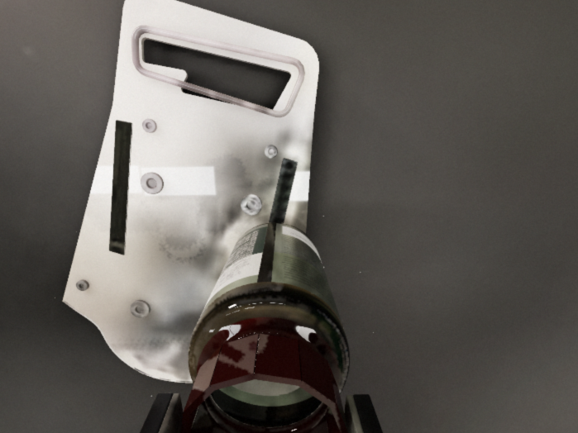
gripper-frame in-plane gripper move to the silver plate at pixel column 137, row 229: left: 3.9 in, then up: 1.0 in
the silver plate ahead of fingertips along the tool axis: 4.3 in
